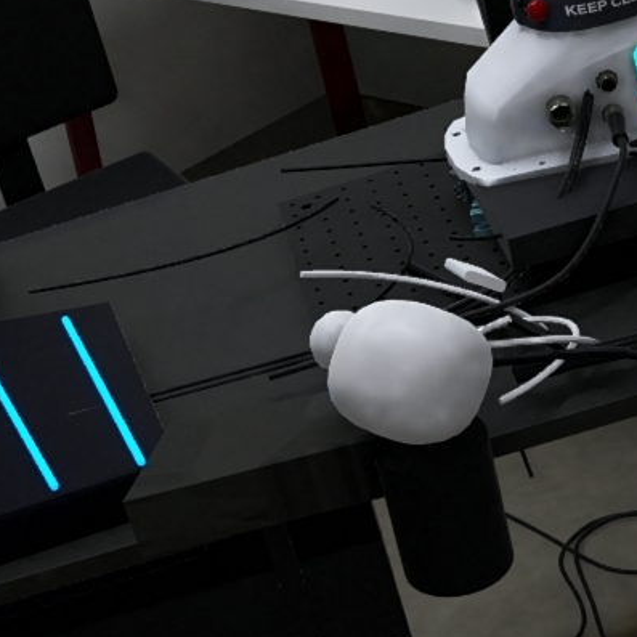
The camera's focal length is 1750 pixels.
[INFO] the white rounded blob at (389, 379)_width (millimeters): 126
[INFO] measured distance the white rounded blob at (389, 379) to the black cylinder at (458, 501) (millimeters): 123
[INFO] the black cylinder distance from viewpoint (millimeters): 1188
